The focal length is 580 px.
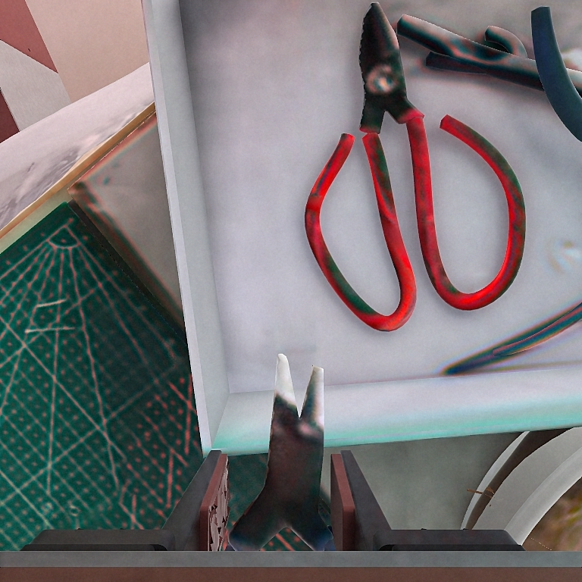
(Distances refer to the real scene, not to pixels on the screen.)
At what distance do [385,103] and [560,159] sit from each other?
0.08 metres

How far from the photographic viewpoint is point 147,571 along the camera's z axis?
89mm

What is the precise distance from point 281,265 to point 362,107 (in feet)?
0.25

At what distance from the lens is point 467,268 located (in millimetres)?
259

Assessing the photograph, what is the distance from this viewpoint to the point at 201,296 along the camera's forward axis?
219 mm

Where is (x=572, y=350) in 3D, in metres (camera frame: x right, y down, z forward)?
(0.127, 0.027, 0.264)

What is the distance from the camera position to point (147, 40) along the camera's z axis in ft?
0.61

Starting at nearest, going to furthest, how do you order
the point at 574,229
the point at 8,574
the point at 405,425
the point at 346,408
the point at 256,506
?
the point at 8,574 < the point at 256,506 < the point at 405,425 < the point at 346,408 < the point at 574,229

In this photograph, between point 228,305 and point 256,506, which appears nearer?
point 256,506

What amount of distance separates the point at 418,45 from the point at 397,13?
0.62 inches

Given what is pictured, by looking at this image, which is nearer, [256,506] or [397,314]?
[256,506]

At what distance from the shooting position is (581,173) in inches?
9.97

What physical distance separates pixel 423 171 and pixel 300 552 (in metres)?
0.18

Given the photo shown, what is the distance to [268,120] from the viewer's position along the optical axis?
25.0cm

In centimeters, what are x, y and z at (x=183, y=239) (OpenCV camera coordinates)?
(-3.6, -1.7, 19.6)

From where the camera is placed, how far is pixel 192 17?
244mm

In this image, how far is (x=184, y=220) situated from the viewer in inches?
7.91
